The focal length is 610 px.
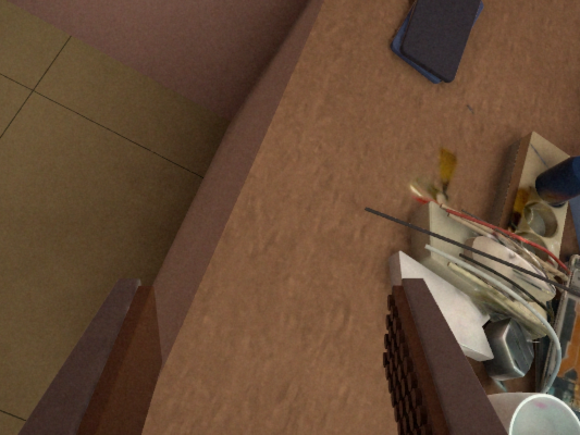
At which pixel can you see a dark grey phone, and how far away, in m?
(451,26), 0.742 m

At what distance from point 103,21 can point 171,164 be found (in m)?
0.34

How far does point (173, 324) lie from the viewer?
64.7cm

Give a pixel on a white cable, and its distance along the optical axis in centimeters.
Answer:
(529, 307), 57.7 centimeters

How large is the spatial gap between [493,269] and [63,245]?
0.91m

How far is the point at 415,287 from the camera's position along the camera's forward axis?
12.2cm

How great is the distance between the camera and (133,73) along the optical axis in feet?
4.63

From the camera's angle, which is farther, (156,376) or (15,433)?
(15,433)

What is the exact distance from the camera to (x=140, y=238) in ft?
4.22

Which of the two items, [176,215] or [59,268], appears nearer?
[59,268]

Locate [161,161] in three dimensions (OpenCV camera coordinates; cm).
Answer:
(-28.7, -12.5, 136.5)

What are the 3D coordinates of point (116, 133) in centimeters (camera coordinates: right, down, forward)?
(-38.1, -18.6, 134.8)

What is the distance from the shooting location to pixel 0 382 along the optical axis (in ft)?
3.61

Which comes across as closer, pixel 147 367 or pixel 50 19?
pixel 147 367

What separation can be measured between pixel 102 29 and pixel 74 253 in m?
0.49

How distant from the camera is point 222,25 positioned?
1199 mm

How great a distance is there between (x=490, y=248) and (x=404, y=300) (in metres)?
0.51

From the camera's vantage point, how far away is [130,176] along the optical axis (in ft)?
4.35

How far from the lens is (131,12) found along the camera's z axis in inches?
49.34
